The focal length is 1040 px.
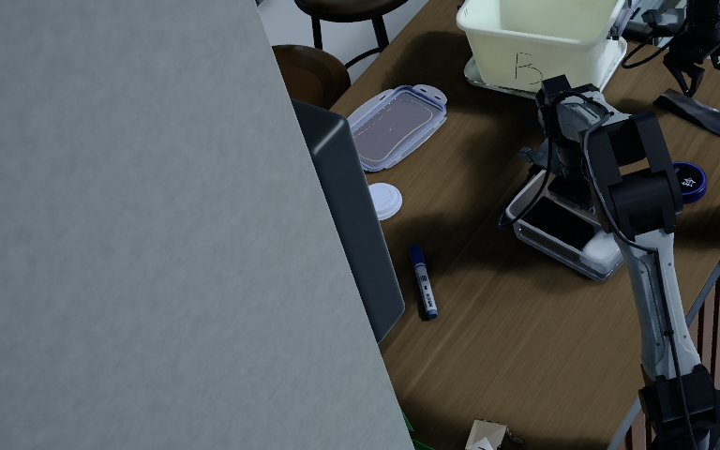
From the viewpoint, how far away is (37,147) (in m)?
0.59

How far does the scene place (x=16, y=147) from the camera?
1.901 feet

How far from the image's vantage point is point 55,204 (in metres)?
0.62

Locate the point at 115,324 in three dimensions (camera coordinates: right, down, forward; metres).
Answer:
(-0.162, 0.066, 0.692)

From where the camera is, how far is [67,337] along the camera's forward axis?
659 mm

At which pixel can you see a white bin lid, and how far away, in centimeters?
(472, 67), 200.3 centimeters

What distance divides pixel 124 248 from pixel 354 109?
1357 mm

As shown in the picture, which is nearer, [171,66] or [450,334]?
[171,66]

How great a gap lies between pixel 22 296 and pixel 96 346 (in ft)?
0.26

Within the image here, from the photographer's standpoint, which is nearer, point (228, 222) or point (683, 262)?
point (228, 222)

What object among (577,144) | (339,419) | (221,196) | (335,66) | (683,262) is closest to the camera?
(221,196)

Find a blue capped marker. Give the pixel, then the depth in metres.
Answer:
(419,262), 1.695 metres

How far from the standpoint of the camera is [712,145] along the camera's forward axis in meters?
1.75

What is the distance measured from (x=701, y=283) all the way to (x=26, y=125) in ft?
4.02

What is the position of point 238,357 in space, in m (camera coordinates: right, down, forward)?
(-0.096, 0.104, 0.818)

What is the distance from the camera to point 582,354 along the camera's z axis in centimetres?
153.5

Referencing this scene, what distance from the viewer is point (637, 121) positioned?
1222 mm

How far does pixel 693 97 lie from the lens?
1.83m

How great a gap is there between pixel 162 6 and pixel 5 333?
0.22 metres

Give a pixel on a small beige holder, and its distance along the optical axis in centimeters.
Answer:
[487, 441], 145.7 centimeters
